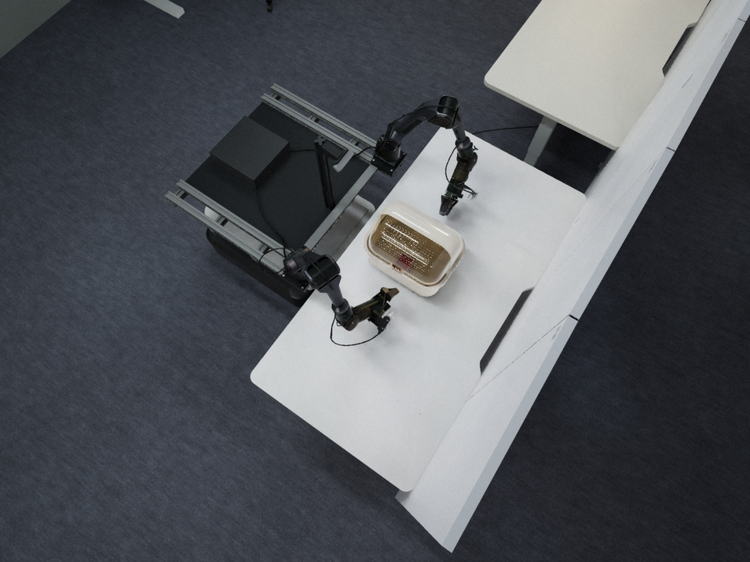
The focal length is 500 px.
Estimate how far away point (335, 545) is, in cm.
229.9
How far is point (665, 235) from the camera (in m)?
2.882
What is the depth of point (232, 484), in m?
2.395
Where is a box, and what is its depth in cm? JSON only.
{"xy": [426, 246], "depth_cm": 175.0}
